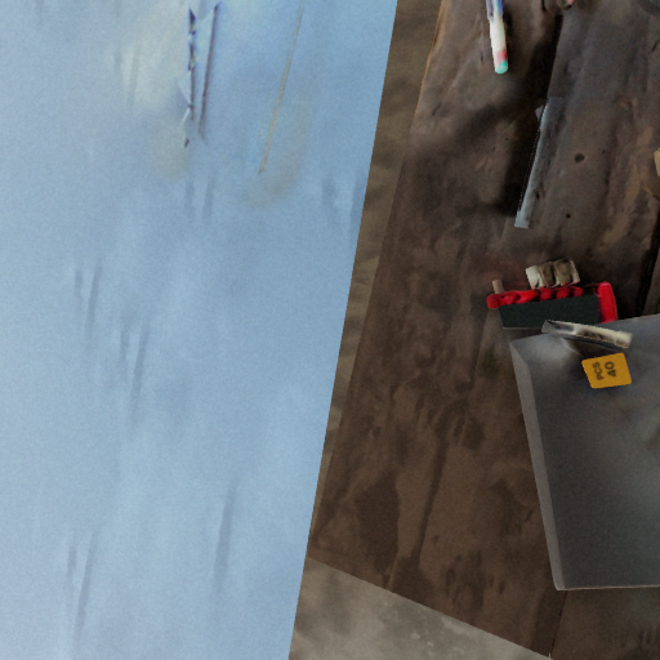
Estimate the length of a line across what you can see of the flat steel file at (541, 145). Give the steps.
Real size: about 17.0 cm
Edge pixels: (520, 226), (554, 98)
Size in pixels = sqrt((554 - 520)^2 + (226 - 98)^2) = 132 px
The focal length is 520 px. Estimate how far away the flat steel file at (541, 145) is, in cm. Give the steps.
Distance from the camera = focal length * real size / size in pixels = 520 * 17.0 / 132 = 67.0 cm
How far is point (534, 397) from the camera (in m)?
0.561
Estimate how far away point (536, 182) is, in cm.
66.3
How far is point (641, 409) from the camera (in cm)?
52.4
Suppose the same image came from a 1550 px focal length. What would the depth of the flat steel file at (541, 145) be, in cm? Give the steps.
Distance from the camera = focal length * real size / size in pixels = 1550 * 17.0 / 132 = 199.6 cm
